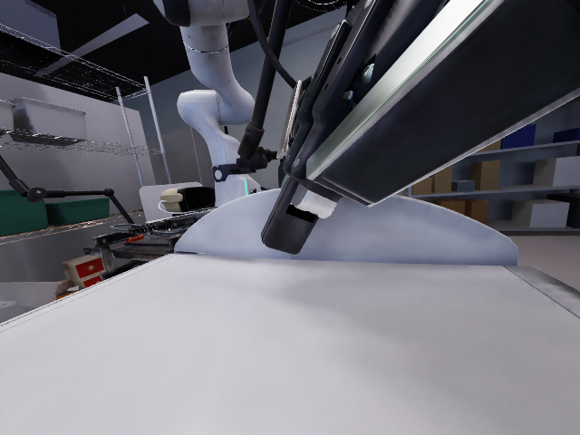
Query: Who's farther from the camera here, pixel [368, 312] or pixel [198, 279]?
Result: Pixel [198, 279]
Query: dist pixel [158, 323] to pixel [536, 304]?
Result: 15.3 cm
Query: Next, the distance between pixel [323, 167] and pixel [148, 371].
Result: 8.9 cm
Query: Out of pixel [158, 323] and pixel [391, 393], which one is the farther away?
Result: Pixel [158, 323]
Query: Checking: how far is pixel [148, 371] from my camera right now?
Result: 6.4 cm
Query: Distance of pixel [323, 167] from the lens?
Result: 6.2 cm
